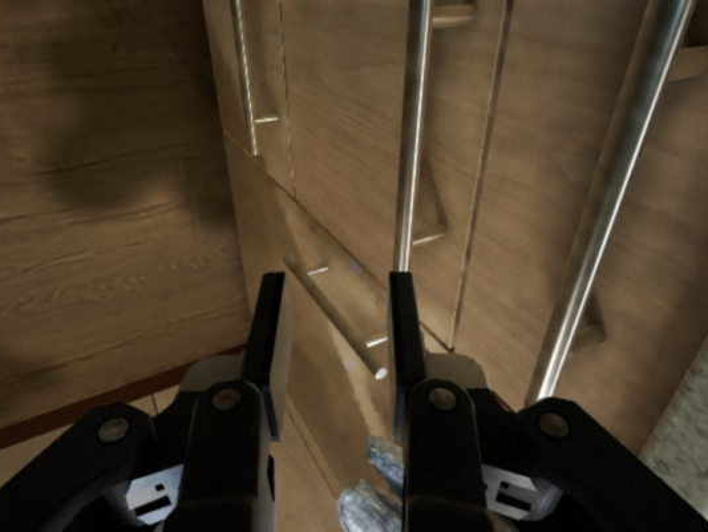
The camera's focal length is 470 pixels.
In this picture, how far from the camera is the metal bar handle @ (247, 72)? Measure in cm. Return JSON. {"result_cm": 48.7}
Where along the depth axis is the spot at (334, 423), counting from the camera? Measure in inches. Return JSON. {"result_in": 26.4}
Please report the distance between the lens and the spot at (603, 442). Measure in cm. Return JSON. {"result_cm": 7.9}
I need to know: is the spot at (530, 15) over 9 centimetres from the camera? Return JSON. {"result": true}
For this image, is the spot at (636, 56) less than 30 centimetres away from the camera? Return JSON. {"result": true}
